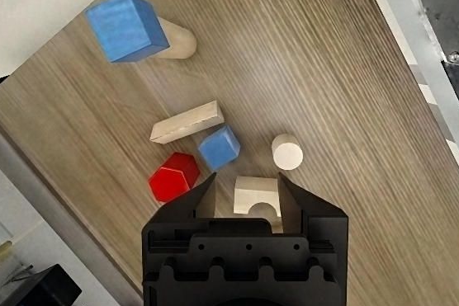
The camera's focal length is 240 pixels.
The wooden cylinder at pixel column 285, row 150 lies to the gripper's right.
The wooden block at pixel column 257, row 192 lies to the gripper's right.
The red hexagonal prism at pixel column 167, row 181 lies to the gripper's left.
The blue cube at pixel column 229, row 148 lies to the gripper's left.
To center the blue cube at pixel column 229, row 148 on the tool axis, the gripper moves 1.8 cm left and 1.7 cm up.
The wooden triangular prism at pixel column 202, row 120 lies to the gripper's left.
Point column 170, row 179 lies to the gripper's left.
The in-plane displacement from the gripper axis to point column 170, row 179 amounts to 7.5 cm left and 1.3 cm down.
